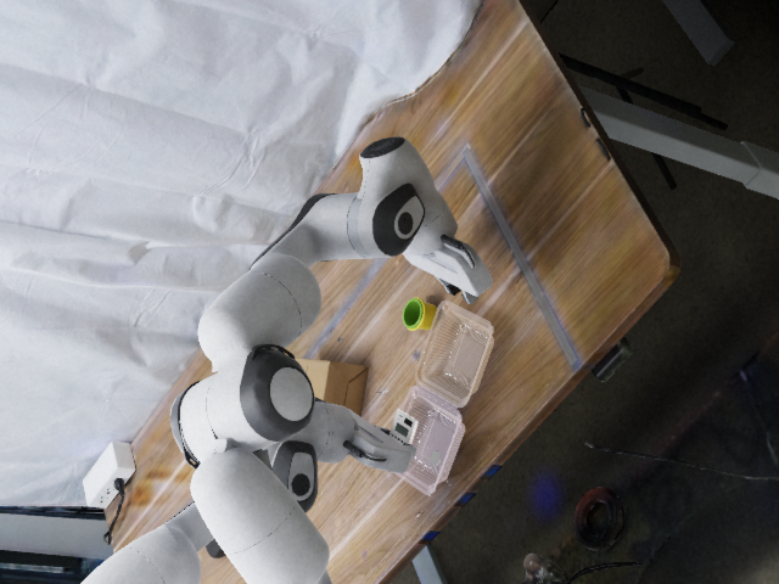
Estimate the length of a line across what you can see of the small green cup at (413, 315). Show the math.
True size ≈ 5.0 cm
Edge pixels: (413, 298), (413, 328)
Apparent size = 328 - 298 = 30 px
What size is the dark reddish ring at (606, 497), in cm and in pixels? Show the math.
True size ≈ 13.7 cm
Edge pixels: (598, 486), (598, 551)
Apparent size = 551 - 486 = 65 px
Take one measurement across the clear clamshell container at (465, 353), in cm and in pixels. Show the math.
True size ≈ 28.8 cm
Edge pixels: (410, 484), (471, 312)
Apparent size = √((471 - 410)² + (484 - 312)²) = 182 px
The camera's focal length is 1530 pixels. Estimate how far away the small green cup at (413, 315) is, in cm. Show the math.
Distance = focal length × true size / apparent size = 1530 × 5.0 / 30 = 255.0 cm
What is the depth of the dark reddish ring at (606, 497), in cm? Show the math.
Distance = focal length × true size / apparent size = 1530 × 13.7 / 65 = 322.5 cm
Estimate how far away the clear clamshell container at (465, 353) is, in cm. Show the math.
Distance = focal length × true size / apparent size = 1530 × 28.8 / 182 = 242.1 cm
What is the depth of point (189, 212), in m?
2.826
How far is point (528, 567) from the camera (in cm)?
336.3
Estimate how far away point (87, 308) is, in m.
2.935
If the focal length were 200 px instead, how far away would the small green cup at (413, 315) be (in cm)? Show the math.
Distance = focal length × true size / apparent size = 200 × 5.0 / 30 = 33.3 cm
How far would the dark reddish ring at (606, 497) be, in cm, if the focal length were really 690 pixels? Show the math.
Distance = focal length × true size / apparent size = 690 × 13.7 / 65 = 145.4 cm
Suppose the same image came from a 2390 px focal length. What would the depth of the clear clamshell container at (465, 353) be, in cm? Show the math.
Distance = focal length × true size / apparent size = 2390 × 28.8 / 182 = 378.2 cm
